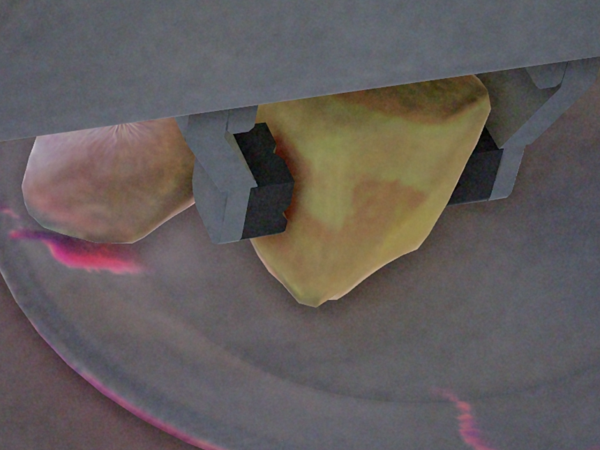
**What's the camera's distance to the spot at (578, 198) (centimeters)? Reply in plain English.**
The picture puts the spot at (578, 198) at a depth of 47.1 centimeters.

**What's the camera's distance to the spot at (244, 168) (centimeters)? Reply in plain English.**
The picture puts the spot at (244, 168) at a depth of 41.2 centimeters.

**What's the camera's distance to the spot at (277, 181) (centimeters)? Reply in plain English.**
The picture puts the spot at (277, 181) at a depth of 42.1 centimeters.

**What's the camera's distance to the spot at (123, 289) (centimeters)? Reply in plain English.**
The picture puts the spot at (123, 289) at a depth of 44.5 centimeters.

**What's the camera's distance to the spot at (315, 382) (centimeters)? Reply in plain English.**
The picture puts the spot at (315, 382) at a depth of 42.9 centimeters.

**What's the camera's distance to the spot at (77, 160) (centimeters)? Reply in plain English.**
The picture puts the spot at (77, 160) at a depth of 44.6 centimeters.

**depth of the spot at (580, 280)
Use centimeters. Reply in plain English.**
The spot at (580, 280) is at a depth of 45.0 centimeters.

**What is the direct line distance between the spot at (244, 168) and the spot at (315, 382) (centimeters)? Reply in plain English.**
Between the spot at (244, 168) and the spot at (315, 382), the distance is 4.8 centimeters.

